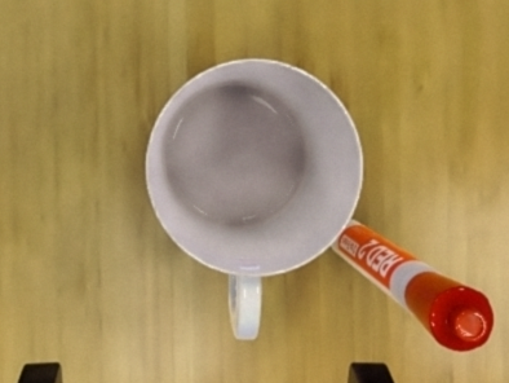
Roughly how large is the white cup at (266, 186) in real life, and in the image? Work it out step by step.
True size ≈ 8.0 cm
Endpoints: (194, 77), (314, 258)
Apparent size = sqrt((314 - 194)^2 + (258 - 77)^2) = 217 px
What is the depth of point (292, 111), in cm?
26.5
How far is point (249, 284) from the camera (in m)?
0.205
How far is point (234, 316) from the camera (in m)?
0.219
